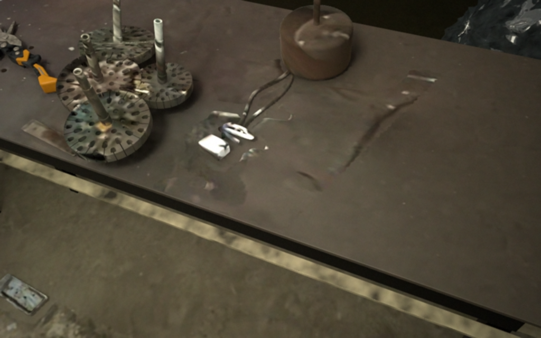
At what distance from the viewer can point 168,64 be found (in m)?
0.733

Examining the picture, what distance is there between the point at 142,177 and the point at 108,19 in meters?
0.405

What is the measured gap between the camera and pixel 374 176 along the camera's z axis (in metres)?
0.621

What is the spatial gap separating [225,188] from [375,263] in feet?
0.714

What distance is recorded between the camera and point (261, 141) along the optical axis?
67.0cm

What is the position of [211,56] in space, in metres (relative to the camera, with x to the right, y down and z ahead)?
(-0.102, -0.195, 0.797)

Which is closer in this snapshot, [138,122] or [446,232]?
[446,232]

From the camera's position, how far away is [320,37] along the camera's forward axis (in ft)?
2.300

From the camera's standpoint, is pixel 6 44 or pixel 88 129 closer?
pixel 88 129

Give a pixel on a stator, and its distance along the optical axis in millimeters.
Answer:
[118,119], 647 millimeters

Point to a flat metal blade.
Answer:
[34,125]

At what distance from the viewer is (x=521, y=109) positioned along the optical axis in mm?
681

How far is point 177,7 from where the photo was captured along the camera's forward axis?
896 millimetres

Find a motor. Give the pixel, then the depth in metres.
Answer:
[329,42], 0.693 metres

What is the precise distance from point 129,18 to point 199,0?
139 millimetres

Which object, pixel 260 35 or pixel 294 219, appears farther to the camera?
pixel 260 35

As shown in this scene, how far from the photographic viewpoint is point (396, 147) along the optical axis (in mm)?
650

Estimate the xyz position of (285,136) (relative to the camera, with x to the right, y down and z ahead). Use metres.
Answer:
(0.022, -0.047, 0.674)

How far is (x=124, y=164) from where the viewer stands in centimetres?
65.7

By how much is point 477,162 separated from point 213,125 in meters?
0.377
